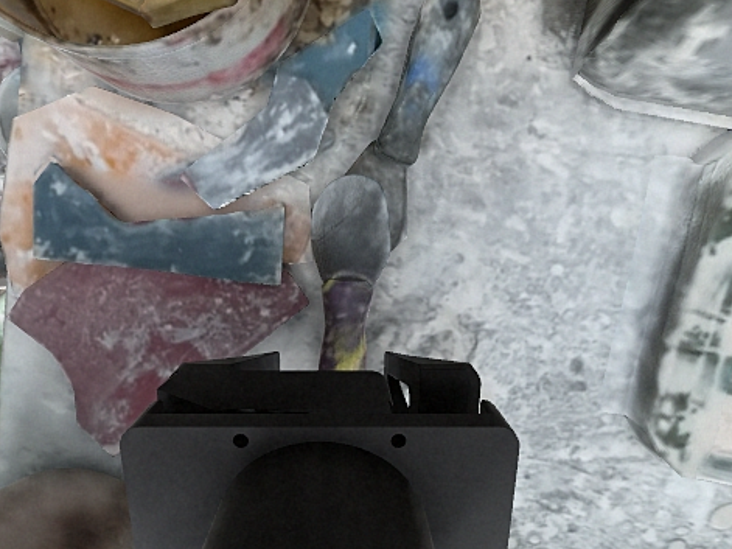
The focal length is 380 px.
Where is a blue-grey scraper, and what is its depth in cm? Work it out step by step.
Pixel: (306, 97)
Edge pixels: (210, 206), (375, 23)
Size in the image = sqrt((375 - 210)^2 + (206 - 23)^2) = 246 px
Actual size: about 15.9 cm
Depth = focal length * actual size / size in the image = 380 * 15.9 / 246 = 24.6 cm
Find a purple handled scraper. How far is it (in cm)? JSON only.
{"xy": [358, 251], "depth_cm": 25.3}
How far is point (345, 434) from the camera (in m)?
0.095
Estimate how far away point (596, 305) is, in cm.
27.0
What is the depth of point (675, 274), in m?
0.252
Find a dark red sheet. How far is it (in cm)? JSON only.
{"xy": [106, 349], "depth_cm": 25.9}
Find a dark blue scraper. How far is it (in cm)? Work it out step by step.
Pixel: (58, 193)
Edge pixels: (32, 209), (282, 237)
Size in the image = sqrt((282 - 32)^2 + (237 - 209)^2) = 252 px
Actual size: about 16.0 cm
Depth = focal length * actual size / size in the image = 380 * 16.0 / 252 = 24.1 cm
